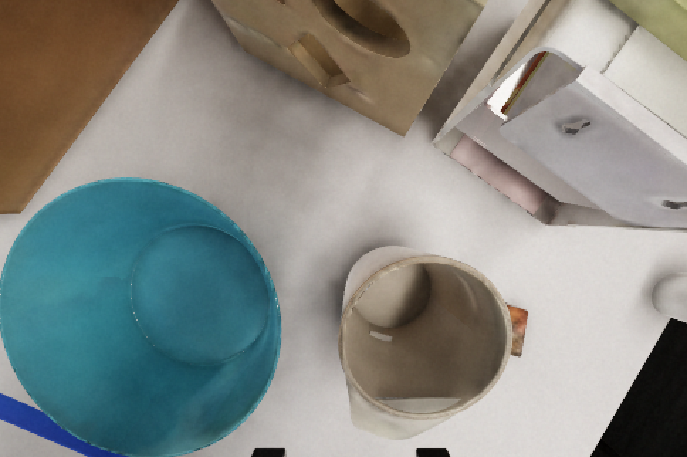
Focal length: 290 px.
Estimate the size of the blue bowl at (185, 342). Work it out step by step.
True size ≈ 17.9 cm
Edges: (35, 213), (244, 422)
Size in the image = sqrt((244 - 35)^2 + (422 - 213)^2) = 296 px
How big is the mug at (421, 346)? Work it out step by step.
True size ≈ 8.2 cm
Edges: (338, 334), (508, 359)
Size in the image = sqrt((508 - 338)^2 + (359 - 334)^2) = 172 px
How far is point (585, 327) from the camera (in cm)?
23.9
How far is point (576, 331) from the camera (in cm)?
23.9
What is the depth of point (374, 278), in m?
0.132
